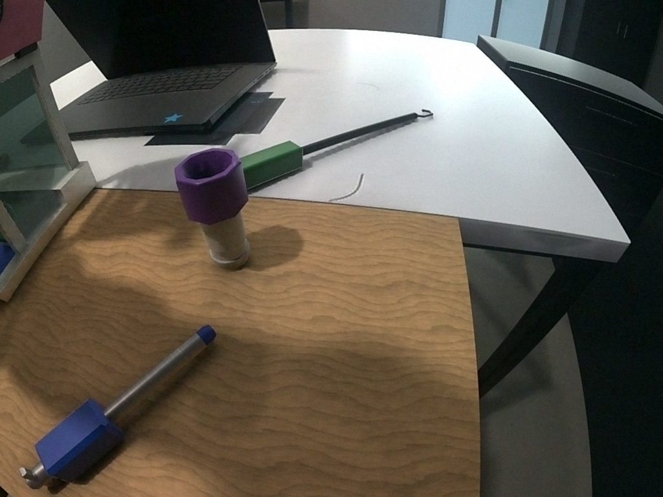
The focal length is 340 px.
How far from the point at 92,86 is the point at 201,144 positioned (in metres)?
0.530

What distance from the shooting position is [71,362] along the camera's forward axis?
0.150 metres

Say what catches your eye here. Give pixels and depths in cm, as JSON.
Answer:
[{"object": "hook", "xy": [278, 162], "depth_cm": 25.7}]

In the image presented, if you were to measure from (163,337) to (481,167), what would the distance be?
0.939ft

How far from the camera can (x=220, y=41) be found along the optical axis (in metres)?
0.451

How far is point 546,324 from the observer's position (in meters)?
0.334

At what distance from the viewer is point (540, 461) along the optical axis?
26.80 inches

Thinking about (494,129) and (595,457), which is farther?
(595,457)

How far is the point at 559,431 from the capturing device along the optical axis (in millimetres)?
731

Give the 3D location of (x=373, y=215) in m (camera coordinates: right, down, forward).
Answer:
(0.029, -0.023, 0.237)

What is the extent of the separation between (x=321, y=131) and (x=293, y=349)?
23.5cm

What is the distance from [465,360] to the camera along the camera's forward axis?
158 mm

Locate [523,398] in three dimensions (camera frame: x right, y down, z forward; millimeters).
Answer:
(557, 437, 820)

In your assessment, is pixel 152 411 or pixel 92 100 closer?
pixel 152 411

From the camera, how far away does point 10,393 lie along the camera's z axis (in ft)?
0.422

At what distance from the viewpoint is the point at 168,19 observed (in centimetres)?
40.2

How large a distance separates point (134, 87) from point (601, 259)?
0.661 m

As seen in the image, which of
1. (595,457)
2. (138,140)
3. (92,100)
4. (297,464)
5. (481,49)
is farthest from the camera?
(481,49)
